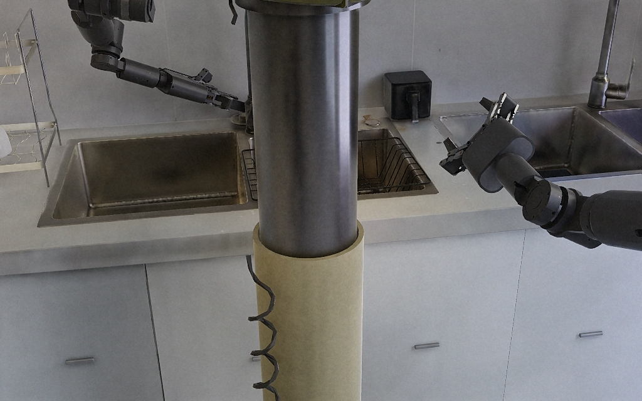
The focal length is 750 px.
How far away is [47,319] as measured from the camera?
141.1cm

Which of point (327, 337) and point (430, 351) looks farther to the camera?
point (430, 351)

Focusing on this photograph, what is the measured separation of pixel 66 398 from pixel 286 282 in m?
0.736

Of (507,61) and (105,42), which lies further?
(507,61)

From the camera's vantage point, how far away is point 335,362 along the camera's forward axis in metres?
1.075

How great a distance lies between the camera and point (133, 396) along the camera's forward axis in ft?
5.010

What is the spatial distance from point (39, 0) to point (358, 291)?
42.99 inches

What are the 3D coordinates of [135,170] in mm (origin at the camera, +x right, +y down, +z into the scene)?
(-446, -73, 1799)

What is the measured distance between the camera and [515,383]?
5.524 feet

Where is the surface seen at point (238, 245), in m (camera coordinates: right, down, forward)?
(-0.153, 0.084, 1.382)

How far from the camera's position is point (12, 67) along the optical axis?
1.405m

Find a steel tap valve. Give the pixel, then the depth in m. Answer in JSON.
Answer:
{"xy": [614, 88], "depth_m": 1.876}

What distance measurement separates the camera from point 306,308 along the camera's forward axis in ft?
3.348

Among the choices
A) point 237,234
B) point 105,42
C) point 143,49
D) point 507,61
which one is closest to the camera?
point 237,234

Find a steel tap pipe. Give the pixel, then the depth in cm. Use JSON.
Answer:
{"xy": [607, 28], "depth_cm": 181.8}

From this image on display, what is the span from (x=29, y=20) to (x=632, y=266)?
1.436 m

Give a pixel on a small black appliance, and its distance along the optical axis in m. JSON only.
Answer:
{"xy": [412, 88], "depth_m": 1.806}

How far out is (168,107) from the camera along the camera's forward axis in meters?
1.843

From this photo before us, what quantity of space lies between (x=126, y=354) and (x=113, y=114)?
0.637m

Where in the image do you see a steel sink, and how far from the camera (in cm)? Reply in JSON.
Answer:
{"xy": [57, 182], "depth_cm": 155.8}

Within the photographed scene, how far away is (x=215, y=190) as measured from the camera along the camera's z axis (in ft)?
6.084
